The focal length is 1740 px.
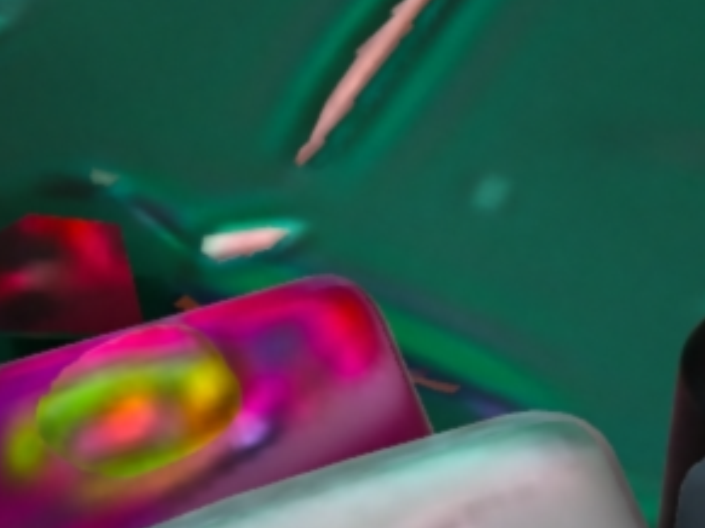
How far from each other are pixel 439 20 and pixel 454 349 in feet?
0.12

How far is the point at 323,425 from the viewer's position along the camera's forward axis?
14.5cm

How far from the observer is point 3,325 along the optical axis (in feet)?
0.56

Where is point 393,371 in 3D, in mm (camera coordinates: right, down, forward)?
(3, 9, 148)

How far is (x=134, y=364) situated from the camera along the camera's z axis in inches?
5.68

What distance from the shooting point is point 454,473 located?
9.4 centimetres

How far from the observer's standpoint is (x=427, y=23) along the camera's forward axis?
195mm

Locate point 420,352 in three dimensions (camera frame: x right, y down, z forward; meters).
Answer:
(0.007, 0.009, 0.187)

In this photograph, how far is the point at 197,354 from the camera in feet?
0.48

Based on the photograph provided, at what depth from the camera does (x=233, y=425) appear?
0.474ft

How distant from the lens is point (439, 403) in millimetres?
186

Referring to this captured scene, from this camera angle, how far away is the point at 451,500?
0.09 metres

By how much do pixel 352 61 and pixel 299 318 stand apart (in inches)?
2.08

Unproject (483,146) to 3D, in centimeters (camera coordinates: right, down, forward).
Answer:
(1.4, -1.3, 19.3)
